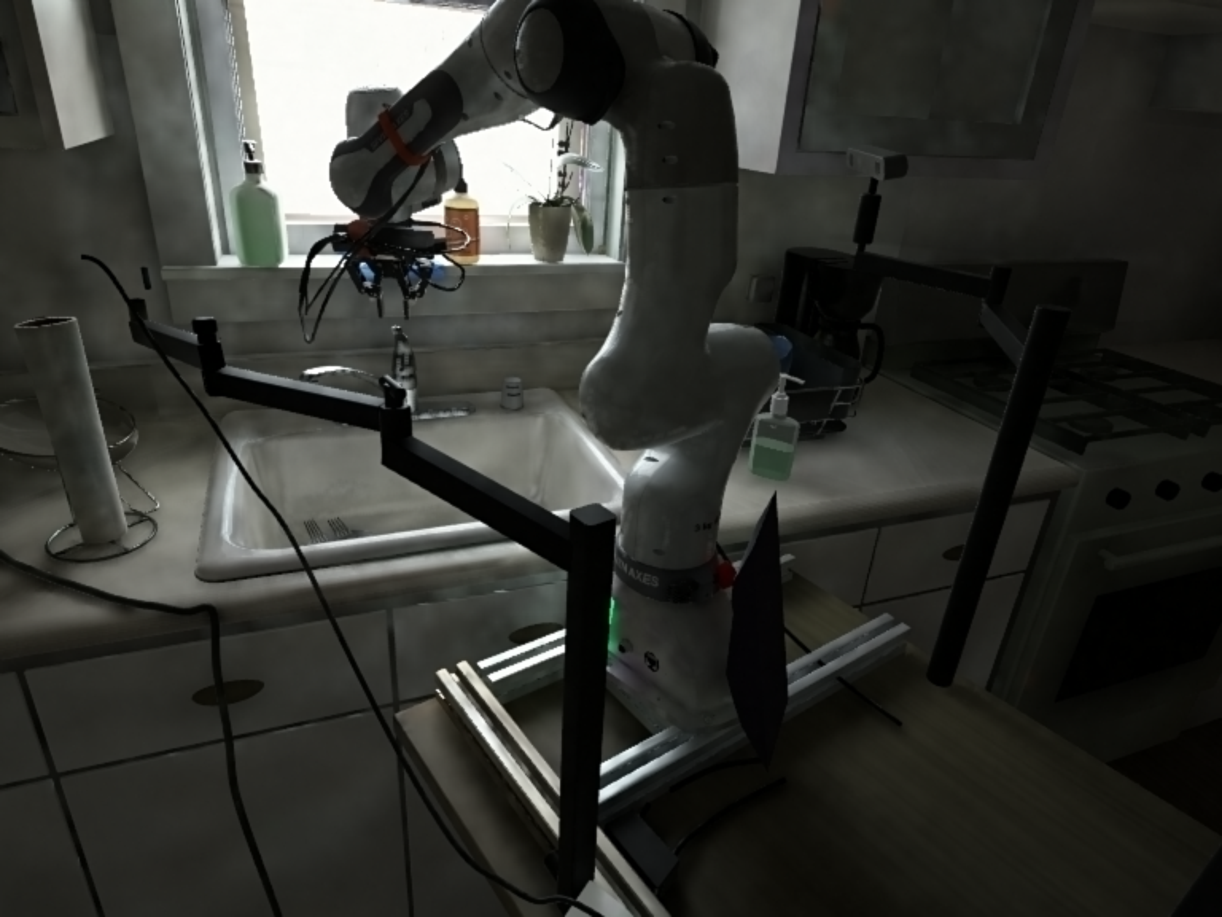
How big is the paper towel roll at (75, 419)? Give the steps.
Real size ≈ 28.5 cm
Opposite edges: (43, 316), (114, 539)
Apparent size = √((114 - 43)² + (539 - 316)²) = 234 px
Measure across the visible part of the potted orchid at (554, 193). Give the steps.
Real size ≈ 22.7 cm
Opposite edges: (546, 262), (561, 140)
Apparent size = √((561 - 546)² + (262 - 140)²) = 123 px
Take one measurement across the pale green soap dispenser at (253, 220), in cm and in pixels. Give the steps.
Real size ≈ 8.4 cm
Opposite edges: (232, 223), (284, 216)
Apparent size = √((284 - 232)² + (223 - 216)²) = 52 px
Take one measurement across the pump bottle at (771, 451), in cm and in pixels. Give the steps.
Real size ≈ 11.1 cm
Opposite edges: (768, 477), (778, 413)
Apparent size = √((778 - 768)² + (477 - 413)²) = 65 px
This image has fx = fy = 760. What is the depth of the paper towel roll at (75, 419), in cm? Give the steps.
Depth = focal length · real size / apparent size = 760 · 28.5 / 234 = 92.6 cm
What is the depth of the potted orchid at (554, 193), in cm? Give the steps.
Depth = focal length · real size / apparent size = 760 · 22.7 / 123 = 140.3 cm
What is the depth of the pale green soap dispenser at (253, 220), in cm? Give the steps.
Depth = focal length · real size / apparent size = 760 · 8.4 / 52 = 122.8 cm
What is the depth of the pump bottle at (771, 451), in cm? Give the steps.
Depth = focal length · real size / apparent size = 760 · 11.1 / 65 = 129.8 cm
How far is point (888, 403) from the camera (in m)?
1.670
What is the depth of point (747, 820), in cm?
75.2
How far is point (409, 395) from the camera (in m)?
1.381
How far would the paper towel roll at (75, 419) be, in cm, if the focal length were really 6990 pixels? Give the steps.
Depth = focal length · real size / apparent size = 6990 · 28.5 / 234 = 851.3 cm
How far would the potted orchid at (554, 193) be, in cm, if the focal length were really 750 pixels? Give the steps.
Depth = focal length · real size / apparent size = 750 · 22.7 / 123 = 138.4 cm
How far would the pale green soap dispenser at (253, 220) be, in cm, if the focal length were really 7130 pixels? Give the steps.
Depth = focal length · real size / apparent size = 7130 · 8.4 / 52 = 1151.8 cm
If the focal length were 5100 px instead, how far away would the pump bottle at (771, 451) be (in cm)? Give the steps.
Depth = focal length · real size / apparent size = 5100 · 11.1 / 65 = 870.9 cm
